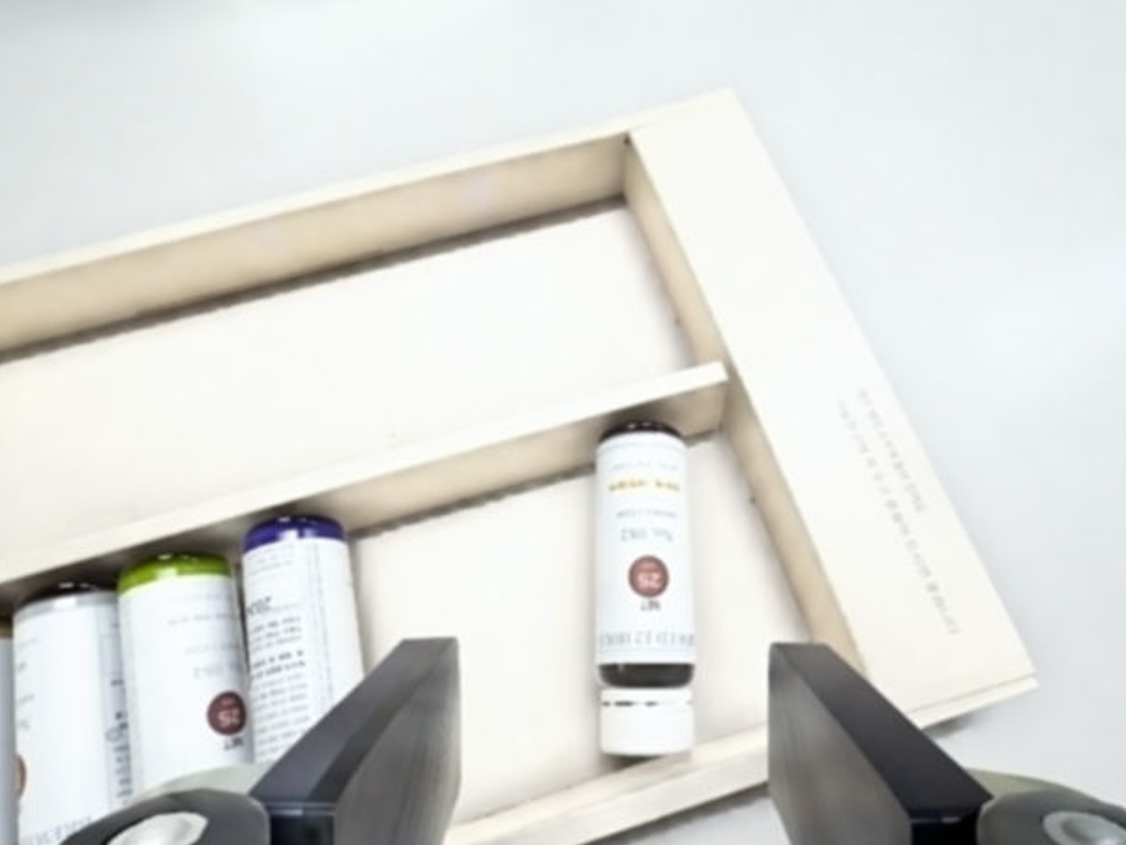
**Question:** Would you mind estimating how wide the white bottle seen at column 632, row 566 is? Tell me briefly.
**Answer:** Roughly 0.023m.

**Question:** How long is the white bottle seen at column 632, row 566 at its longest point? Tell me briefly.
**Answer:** 0.063m end to end.

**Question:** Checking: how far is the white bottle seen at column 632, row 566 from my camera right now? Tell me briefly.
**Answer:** Roughly 0.143m from the viewpoint.

